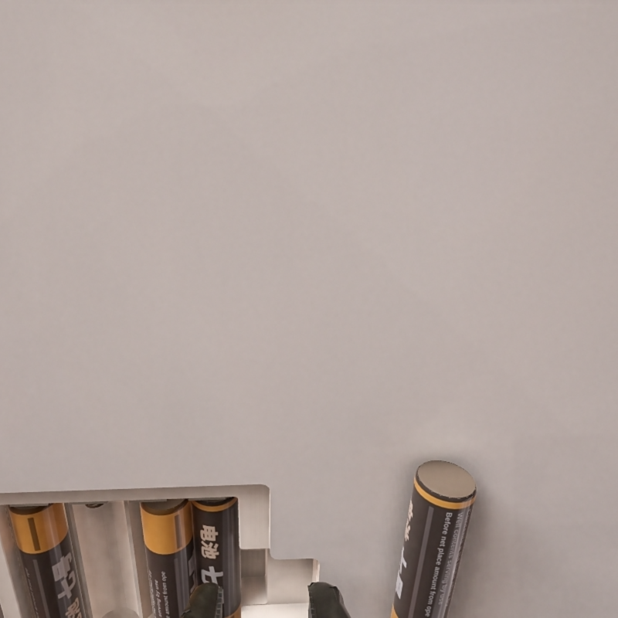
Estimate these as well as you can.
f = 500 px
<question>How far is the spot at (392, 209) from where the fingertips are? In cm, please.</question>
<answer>The gap is 7.4 centimeters.</answer>
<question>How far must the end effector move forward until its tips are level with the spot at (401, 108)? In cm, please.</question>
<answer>Around 1.0 centimeters to go.</answer>
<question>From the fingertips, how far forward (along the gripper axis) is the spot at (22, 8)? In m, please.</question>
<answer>0.008 meters.</answer>
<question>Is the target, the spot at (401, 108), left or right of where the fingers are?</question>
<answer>Right, no doubt.</answer>
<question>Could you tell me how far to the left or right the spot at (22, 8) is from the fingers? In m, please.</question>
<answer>My estimate is 0.031 meters to the left.</answer>
